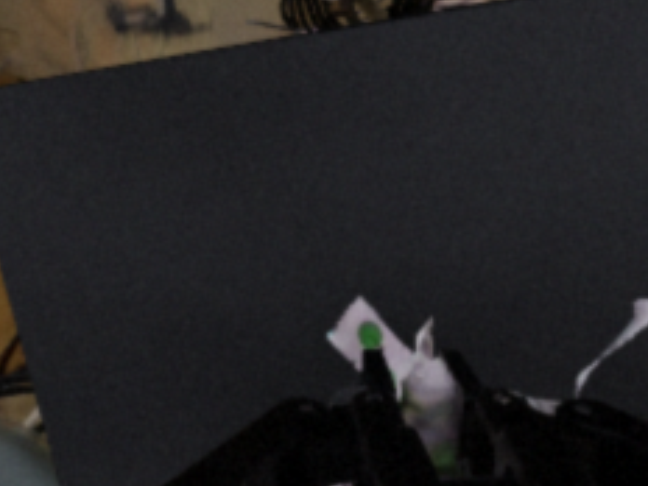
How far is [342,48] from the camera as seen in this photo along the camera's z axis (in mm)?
357

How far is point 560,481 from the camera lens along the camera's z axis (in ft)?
0.253

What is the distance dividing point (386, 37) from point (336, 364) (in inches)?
9.54

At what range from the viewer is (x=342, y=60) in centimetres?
35.8

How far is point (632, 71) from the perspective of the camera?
0.987 ft

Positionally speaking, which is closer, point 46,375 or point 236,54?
point 236,54

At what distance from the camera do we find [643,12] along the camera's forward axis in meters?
0.297

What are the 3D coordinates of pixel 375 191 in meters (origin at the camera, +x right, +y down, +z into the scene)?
(0.037, -0.031, 0.361)

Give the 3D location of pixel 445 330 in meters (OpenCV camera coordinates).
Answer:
(0.093, 0.072, 0.354)

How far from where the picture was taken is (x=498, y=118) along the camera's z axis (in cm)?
32.8

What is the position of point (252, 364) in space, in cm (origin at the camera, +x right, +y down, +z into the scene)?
(-6.7, 11.8, 41.9)

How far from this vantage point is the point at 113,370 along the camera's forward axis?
1.581 ft

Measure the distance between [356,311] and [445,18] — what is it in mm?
213

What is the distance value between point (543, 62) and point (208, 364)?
1.161 feet

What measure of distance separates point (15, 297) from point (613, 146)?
0.574 meters

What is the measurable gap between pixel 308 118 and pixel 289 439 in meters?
0.301

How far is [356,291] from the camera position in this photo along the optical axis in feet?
1.232

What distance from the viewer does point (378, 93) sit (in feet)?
1.156

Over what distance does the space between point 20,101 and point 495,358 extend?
1.569ft
